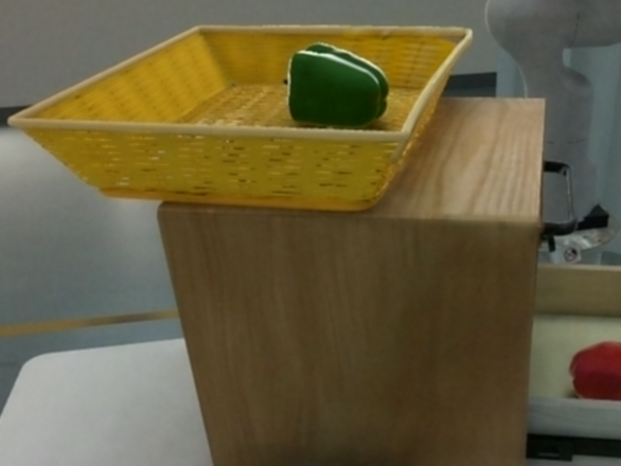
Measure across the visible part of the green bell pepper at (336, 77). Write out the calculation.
Real span ≈ 7.7 cm
Opposite edges: (331, 126), (340, 49)
Span in pixels = √((340 − 331)² + (126 − 49)²) = 78 px
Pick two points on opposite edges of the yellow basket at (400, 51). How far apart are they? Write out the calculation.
Real span ≈ 33.5 cm
Opposite edges: (14, 114), (428, 119)
Span in pixels = √((428 − 14)² + (119 − 114)²) = 414 px
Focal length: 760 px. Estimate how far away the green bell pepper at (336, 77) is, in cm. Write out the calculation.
Depth = focal length × real span ÷ span in pixels = 760 × 7.7 ÷ 78 = 75.0 cm
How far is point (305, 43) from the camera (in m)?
0.875
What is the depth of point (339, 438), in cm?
72.7
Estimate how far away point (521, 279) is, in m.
0.613
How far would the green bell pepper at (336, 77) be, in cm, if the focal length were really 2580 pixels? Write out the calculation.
Depth = focal length × real span ÷ span in pixels = 2580 × 7.7 ÷ 78 = 254.7 cm
